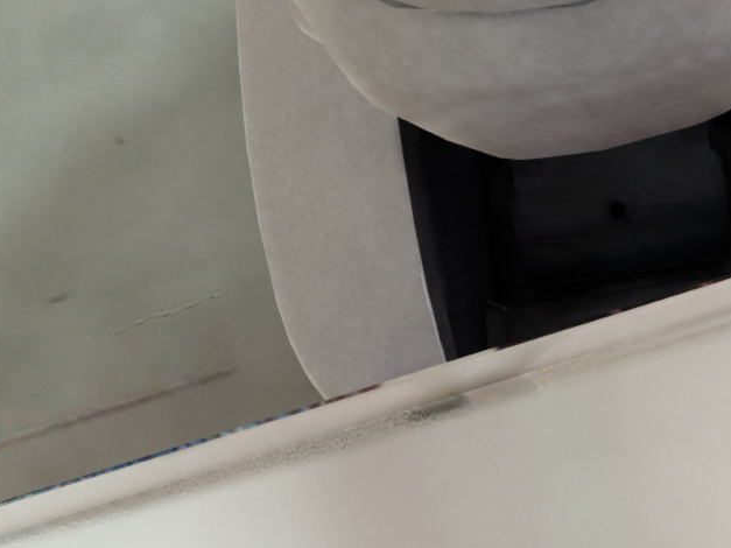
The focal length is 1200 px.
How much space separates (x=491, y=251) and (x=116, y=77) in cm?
57.6

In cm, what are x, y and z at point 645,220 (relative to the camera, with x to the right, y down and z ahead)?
(23.5, -4.4, 100.9)

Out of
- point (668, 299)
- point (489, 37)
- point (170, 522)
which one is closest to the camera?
point (489, 37)

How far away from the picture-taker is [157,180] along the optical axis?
4.666ft

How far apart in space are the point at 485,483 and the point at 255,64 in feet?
2.124

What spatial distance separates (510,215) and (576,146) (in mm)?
669

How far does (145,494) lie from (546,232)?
1.958 ft

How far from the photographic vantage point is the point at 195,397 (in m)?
1.338

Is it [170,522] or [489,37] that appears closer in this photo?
[489,37]

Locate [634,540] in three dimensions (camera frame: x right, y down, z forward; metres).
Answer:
(0.100, 0.099, 0.442)

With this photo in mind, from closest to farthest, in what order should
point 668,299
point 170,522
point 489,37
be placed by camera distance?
point 489,37 → point 668,299 → point 170,522

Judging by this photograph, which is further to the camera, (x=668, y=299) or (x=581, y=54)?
(x=668, y=299)

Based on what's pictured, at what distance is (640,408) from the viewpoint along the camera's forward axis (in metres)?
0.454

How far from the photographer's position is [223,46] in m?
1.446

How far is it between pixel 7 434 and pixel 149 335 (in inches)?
8.06

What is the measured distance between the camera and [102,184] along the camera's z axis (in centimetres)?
144.1

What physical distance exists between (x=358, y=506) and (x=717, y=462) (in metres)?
0.138

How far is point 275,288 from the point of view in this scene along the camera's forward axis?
998 millimetres

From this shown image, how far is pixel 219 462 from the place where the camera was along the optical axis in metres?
0.487

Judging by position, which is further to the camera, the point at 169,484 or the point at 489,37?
the point at 169,484

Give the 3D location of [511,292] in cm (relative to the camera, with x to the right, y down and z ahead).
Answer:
(14.0, 1.8, 115.0)

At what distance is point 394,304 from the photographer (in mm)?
936

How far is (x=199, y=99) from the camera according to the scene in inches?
56.52
